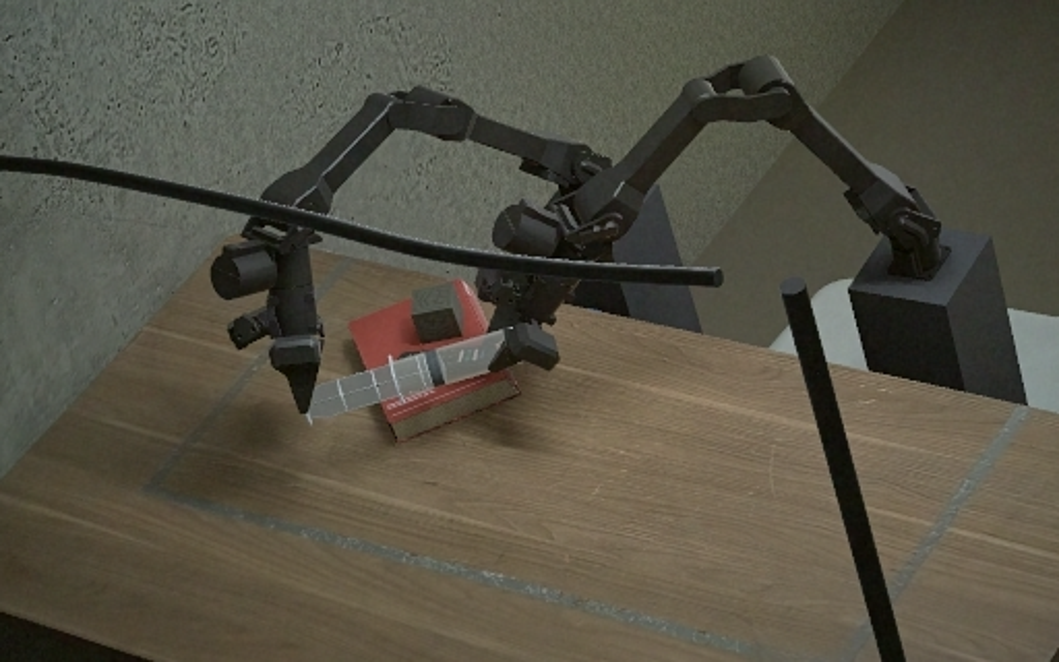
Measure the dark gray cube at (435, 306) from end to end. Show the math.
Actual span ≈ 7.4 cm
Edge pixels: (431, 285), (443, 341)
Span in the image = √((443 - 431)² + (341 - 285)²) = 57 px
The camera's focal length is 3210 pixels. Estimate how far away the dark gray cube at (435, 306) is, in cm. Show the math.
Distance from the camera = focal length × actual span / span in the image = 3210 × 7.4 / 57 = 416.7 cm
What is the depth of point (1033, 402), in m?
4.588
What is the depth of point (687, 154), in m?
5.535
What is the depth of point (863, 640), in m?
3.625
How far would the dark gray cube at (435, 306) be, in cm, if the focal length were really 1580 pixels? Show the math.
Distance from the camera = focal length × actual span / span in the image = 1580 × 7.4 / 57 = 205.1 cm
